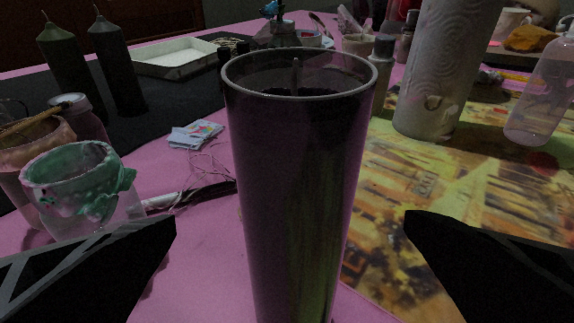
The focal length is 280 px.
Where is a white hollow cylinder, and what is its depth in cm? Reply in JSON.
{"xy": [458, 53], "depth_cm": 26.8}
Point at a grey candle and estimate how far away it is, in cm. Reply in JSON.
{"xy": [113, 52], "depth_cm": 34.5}
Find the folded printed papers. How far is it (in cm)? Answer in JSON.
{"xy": [186, 133], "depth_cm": 33.1}
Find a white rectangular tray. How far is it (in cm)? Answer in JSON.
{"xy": [184, 65], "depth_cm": 47.1}
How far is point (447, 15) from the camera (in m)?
0.257
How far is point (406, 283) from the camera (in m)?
0.185
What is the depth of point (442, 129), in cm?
31.5
